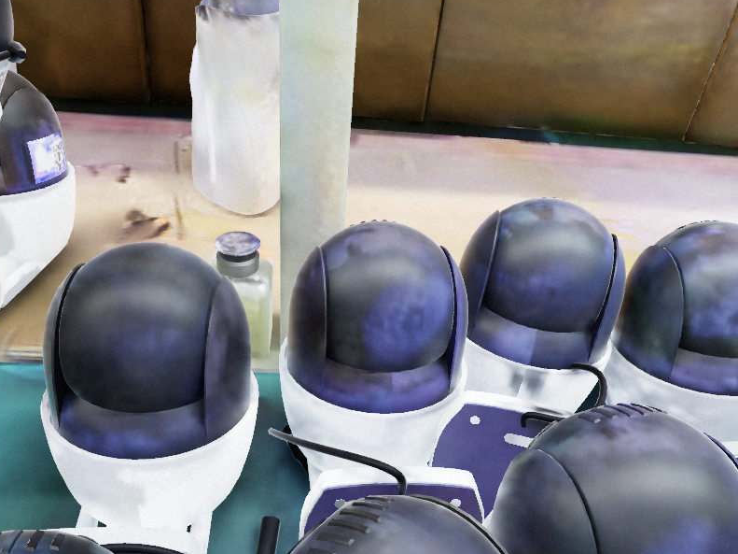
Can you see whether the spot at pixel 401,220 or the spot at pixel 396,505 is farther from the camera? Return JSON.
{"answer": "spot at pixel 401,220"}
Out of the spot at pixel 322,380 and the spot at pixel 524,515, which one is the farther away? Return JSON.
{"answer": "spot at pixel 322,380"}
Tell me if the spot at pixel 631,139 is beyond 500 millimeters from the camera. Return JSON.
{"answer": true}
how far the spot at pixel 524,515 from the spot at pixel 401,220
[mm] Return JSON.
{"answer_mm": 459}
